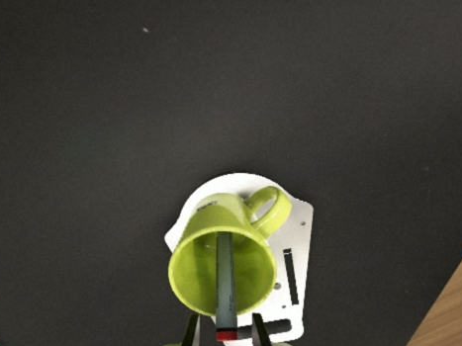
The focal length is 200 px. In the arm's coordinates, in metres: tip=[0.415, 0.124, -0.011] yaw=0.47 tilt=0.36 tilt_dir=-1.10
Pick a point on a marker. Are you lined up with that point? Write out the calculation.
Marker: pixel (224, 268)
Going straight down, the gripper lands at: (225, 312)
Offset right in the picture ≈ -0.002 m
Offset up in the picture ≈ 0.019 m
Picture right, in the arm's axes = (cos(yaw), sin(yaw)) = (cos(0.47), sin(0.47)) = (0.892, 0.453)
Picture up, in the arm's axes = (-sin(yaw), cos(yaw)) = (-0.453, 0.892)
Move = offset right × picture right + offset up × picture up = -0.002 × (0.892, 0.453) + 0.019 × (-0.453, 0.892) = (-0.010, 0.016) m
New position = tip + move = (0.415, 0.124) + (-0.010, 0.016) = (0.405, 0.140) m
Distance to move = √((-0.010)² + 0.016²) = 0.019 m
Lined up (within 0.02 m)? 0.019 < 0.02, so yes
